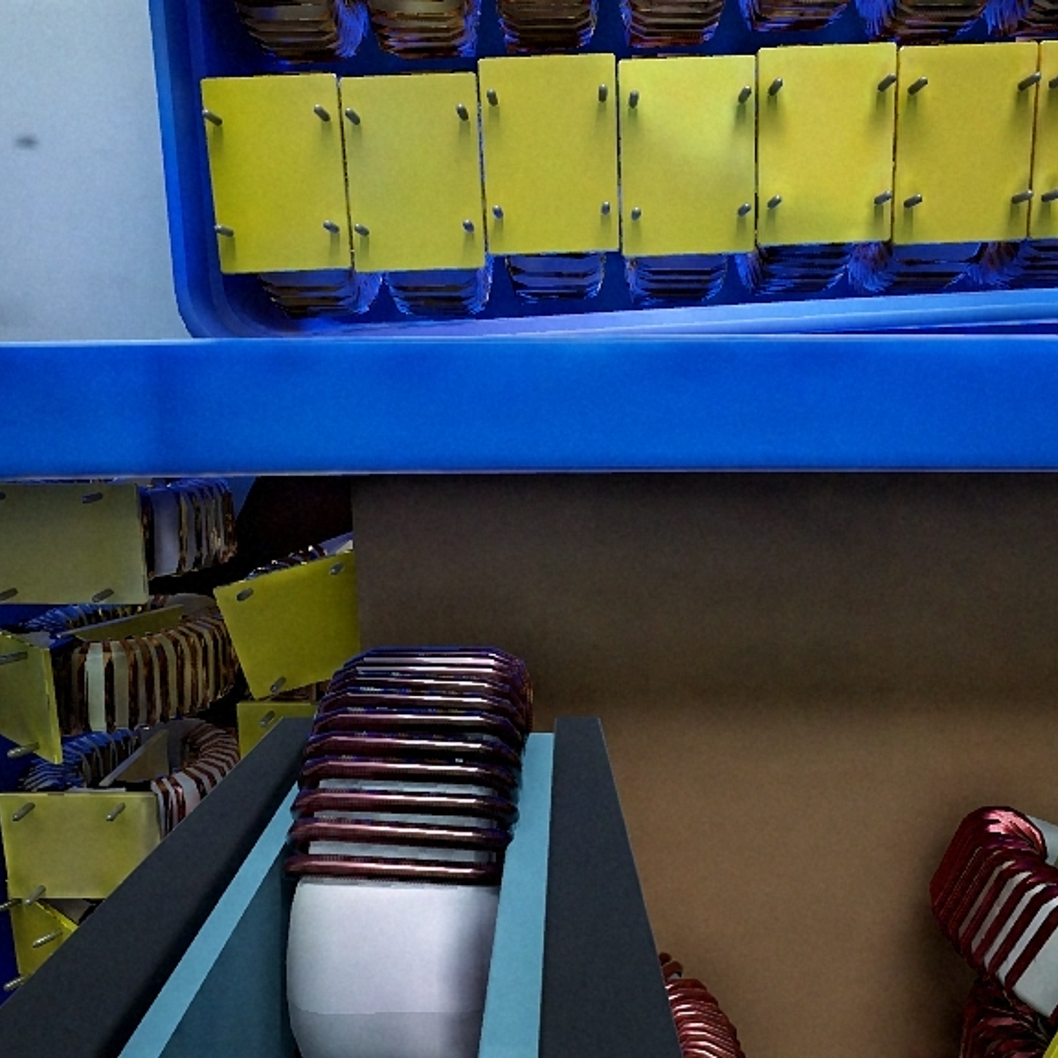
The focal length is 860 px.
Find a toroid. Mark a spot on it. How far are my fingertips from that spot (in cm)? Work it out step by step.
Where the fingertips would meet: pixel (443, 868), depth ≈ 8.2 cm
Toroid: pixel (673, 105), depth ≈ 11.3 cm
Ahead = object depth - fingertip depth = 11.3 - 8.2 = 3.1 cm
Right of the fingertips ≈ 2.6 cm
Down from the fingertips ≈ -8.8 cm
Straight-line distance = √(ahead² + right² + down²) = √(3.1² + 2.6² + (-8.8)²) = 9.7 cm
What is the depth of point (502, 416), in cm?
8.2
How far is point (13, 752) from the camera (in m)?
0.126
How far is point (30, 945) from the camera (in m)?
0.143
